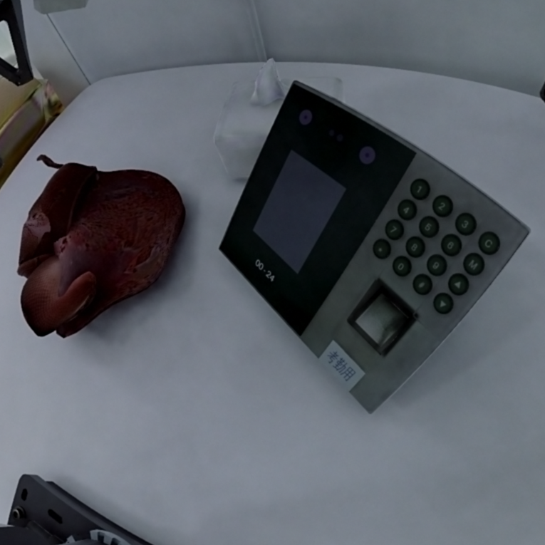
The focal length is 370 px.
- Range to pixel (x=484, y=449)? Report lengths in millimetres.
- 185 millimeters
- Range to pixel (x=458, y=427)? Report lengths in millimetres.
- 196 millimeters
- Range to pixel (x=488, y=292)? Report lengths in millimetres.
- 231 millimeters
